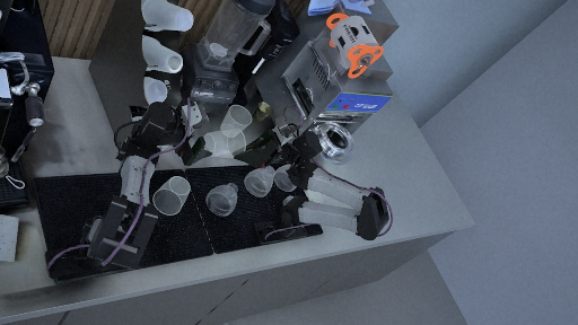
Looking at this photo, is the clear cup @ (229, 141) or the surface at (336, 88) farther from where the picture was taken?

The surface at (336, 88)

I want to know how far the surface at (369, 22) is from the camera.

1.74 metres

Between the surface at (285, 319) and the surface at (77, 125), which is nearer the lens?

The surface at (77, 125)

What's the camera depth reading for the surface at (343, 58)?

1.62 metres

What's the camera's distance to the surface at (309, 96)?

1.81 metres

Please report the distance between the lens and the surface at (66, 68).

1.62 metres

